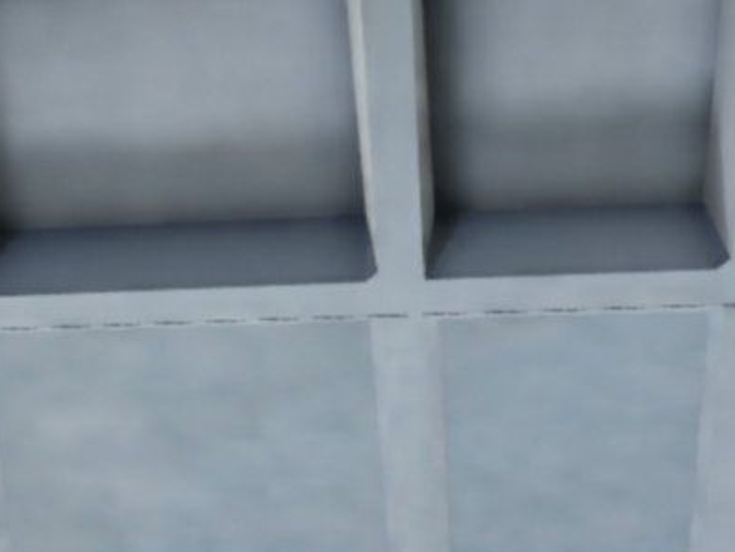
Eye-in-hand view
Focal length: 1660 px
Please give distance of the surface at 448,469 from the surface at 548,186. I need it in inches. about 0.7 inches
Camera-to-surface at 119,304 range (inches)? about 3.2 inches
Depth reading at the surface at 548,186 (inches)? about 3.3 inches
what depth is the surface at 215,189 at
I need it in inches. about 3.3 inches
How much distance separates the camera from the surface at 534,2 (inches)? about 3.0 inches
